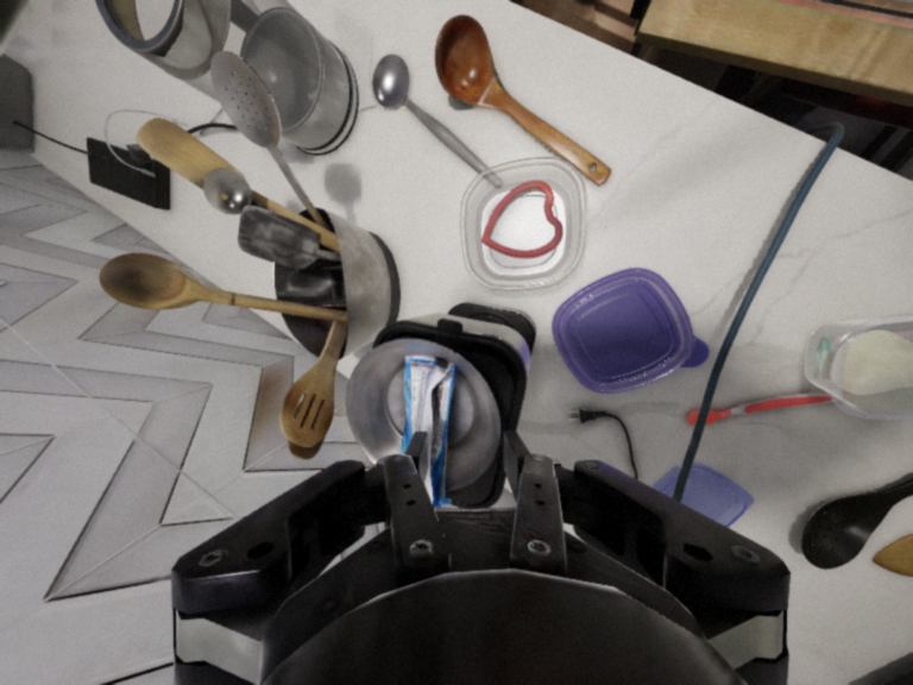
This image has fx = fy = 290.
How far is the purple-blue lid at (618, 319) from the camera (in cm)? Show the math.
True span ≈ 17.2 cm
Edges: (598, 278), (650, 382)
Span in pixels = √((650 − 598)² + (382 − 278)²) = 116 px
Distance = focal length × true span / span in pixels = 290 × 17.2 / 116 = 43.0 cm
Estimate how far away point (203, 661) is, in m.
0.061
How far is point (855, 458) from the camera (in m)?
0.382
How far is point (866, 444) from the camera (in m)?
0.376
